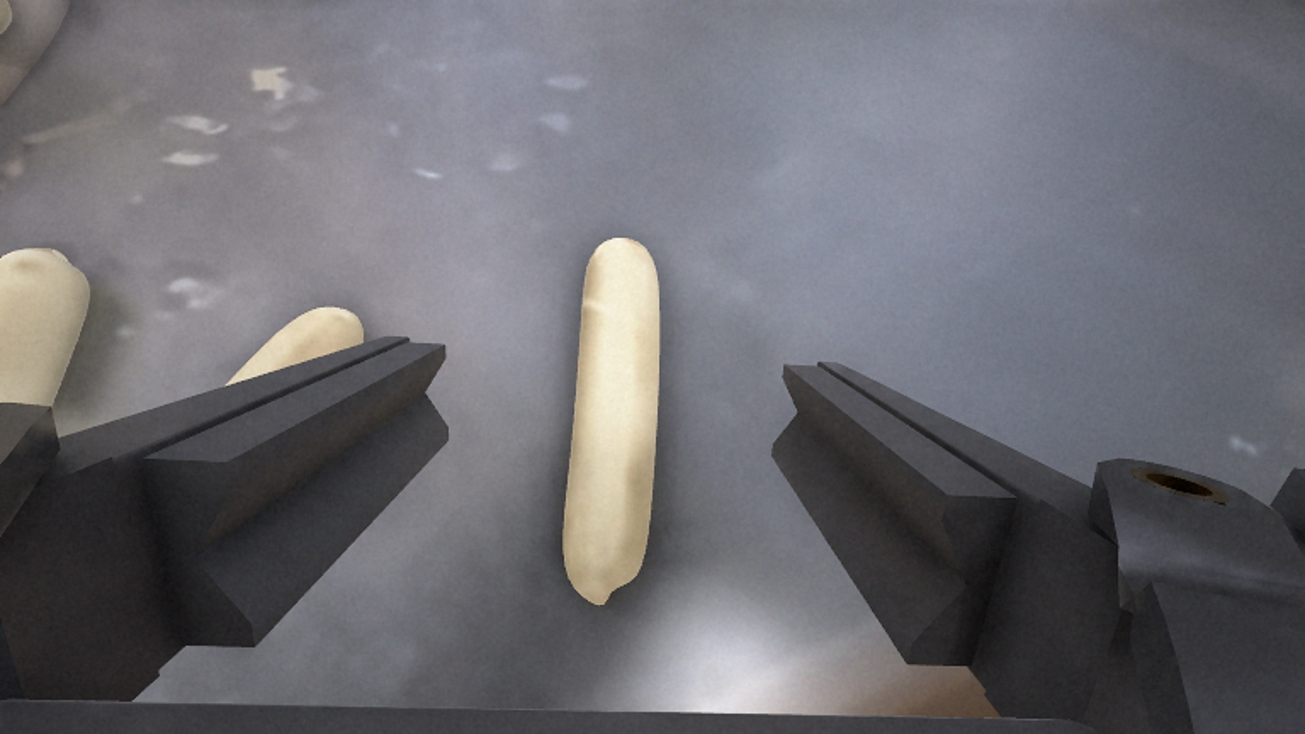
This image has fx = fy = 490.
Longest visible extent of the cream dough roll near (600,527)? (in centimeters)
11.1 cm.

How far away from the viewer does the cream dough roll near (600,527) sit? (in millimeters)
131 mm.

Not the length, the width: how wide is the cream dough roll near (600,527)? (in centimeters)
2.5 cm.

